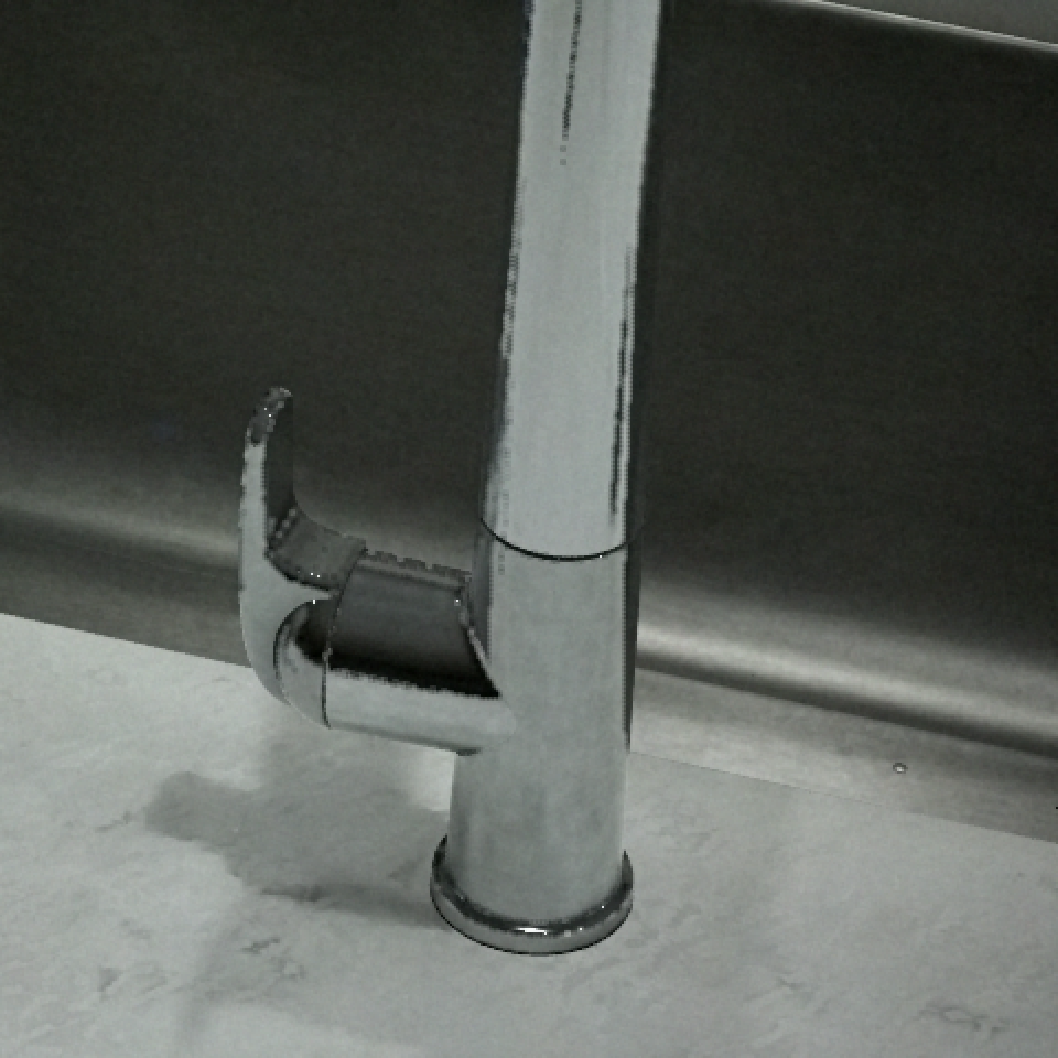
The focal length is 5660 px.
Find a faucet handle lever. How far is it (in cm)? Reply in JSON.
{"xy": [287, 655], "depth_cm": 132.6}
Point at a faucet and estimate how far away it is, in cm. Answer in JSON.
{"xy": [613, 150], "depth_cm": 122.0}
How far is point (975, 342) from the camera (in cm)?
178.9
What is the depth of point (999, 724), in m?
1.815
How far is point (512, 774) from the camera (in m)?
1.321
